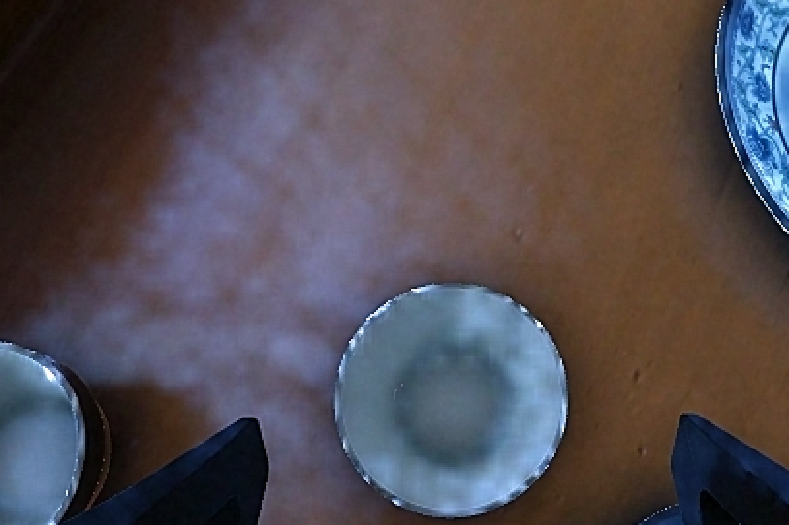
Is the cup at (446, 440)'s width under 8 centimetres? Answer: Yep
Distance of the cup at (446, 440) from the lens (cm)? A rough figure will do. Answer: 18
